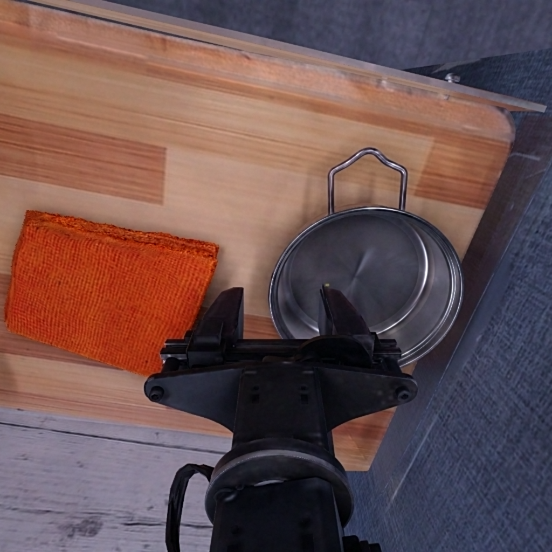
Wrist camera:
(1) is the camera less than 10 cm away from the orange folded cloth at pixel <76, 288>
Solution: nope
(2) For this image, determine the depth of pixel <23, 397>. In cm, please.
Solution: 26.3 cm
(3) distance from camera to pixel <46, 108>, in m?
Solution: 0.182 m
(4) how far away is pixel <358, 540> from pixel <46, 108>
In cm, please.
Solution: 21.8 cm
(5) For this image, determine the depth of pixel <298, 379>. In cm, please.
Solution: 12.7 cm
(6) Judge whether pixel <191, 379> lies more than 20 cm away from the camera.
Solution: nope
